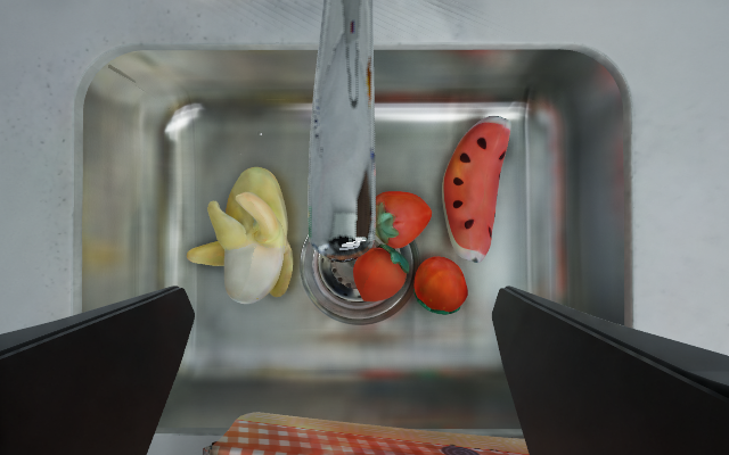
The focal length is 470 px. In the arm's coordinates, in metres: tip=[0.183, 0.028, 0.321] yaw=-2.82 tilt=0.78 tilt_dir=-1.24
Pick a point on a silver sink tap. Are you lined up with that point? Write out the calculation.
Silver sink tap: at (334, 131)
Spot straight below the gripper: (362, 247)
Gap right in the picture ≈ -0.006 m
Gap up in the picture ≈ 0.055 m
Picture right, in the arm's axes = (cos(yaw), sin(yaw)) = (cos(-2.82), sin(-2.82)) = (-0.949, -0.316)
Picture up, in the arm's axes = (-sin(yaw), cos(yaw)) = (0.316, -0.949)
Move = gap right × picture right + gap up × picture up = -0.006 × (-0.949, -0.316) + 0.055 × (0.316, -0.949) = (0.023, -0.050) m
New position = tip + move = (0.183, 0.028) + (0.023, -0.050) = (0.206, -0.022) m
Length of the move = √(0.023² + (-0.050)²) = 0.055 m
Lined up (within 0.02 m)? 0.055 ≥ 0.02, so no
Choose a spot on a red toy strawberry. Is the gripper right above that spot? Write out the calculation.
Red toy strawberry: at (378, 279)
Spot straight below the gripper: (362, 247)
Gap right in the picture ≈ 0.016 m
Gap up in the picture ≈ -0.027 m
Picture right, in the arm's axes = (cos(yaw), sin(yaw)) = (cos(-2.82), sin(-2.82)) = (-0.949, -0.316)
Picture up, in the arm's axes = (-sin(yaw), cos(yaw)) = (0.316, -0.949)
Move = gap right × picture right + gap up × picture up = 0.016 × (-0.949, -0.316) + (-0.027) × (0.316, -0.949) = (-0.024, 0.021) m
New position = tip + move = (0.183, 0.028) + (-0.024, 0.021) = (0.159, 0.049) m
Length of the move = √((-0.024)² + 0.021²) = 0.032 m
Lined up (within 0.02 m)? 0.032 ≥ 0.02, so no
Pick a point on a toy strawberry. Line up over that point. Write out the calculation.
Toy strawberry: at (402, 209)
Spot straight below the gripper: (362, 247)
Gap right in the picture ≈ 0.038 m
Gap up in the picture ≈ 0.037 m
Picture right, in the arm's axes = (cos(yaw), sin(yaw)) = (cos(-2.82), sin(-2.82)) = (-0.949, -0.316)
Picture up, in the arm's axes = (-sin(yaw), cos(yaw)) = (0.316, -0.949)
Move = gap right × picture right + gap up × picture up = 0.038 × (-0.949, -0.316) + 0.037 × (0.316, -0.949) = (-0.024, -0.047) m
New position = tip + move = (0.183, 0.028) + (-0.024, -0.047) = (0.159, -0.019) m
Length of the move = √((-0.024)² + (-0.047)²) = 0.053 m
Already lined up (within 0.02 m)? 0.053 ≥ 0.02, so no
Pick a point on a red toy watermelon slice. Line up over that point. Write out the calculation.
Red toy watermelon slice: at (474, 214)
Spot straight below the gripper: (362, 247)
Gap right in the picture ≈ 0.101 m
Gap up in the picture ≈ 0.033 m
Picture right, in the arm's axes = (cos(yaw), sin(yaw)) = (cos(-2.82), sin(-2.82)) = (-0.949, -0.316)
Picture up, in the arm's axes = (-sin(yaw), cos(yaw)) = (0.316, -0.949)
Move = gap right × picture right + gap up × picture up = 0.101 × (-0.949, -0.316) + 0.033 × (0.316, -0.949) = (-0.085, -0.063) m
New position = tip + move = (0.183, 0.028) + (-0.085, -0.063) = (0.098, -0.035) m
Length of the move = √((-0.085)² + (-0.063)²) = 0.106 m
Already lined up (within 0.02 m)? 0.106 ≥ 0.02, so no
